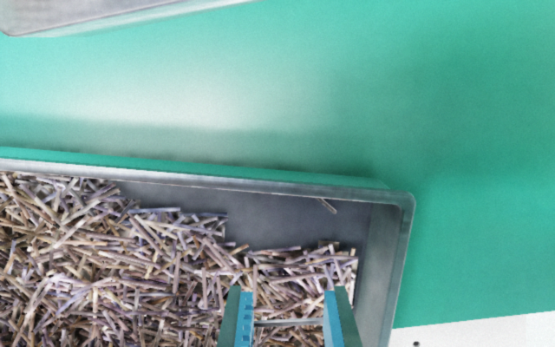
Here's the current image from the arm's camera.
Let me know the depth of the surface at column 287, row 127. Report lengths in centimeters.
20.6 cm

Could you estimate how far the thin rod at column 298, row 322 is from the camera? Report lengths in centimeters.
13.6 cm

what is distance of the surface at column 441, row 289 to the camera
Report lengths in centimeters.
23.0 cm

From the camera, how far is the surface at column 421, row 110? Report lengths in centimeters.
20.1 cm

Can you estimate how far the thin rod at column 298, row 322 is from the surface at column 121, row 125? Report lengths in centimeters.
13.3 cm

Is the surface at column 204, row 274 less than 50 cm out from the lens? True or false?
true

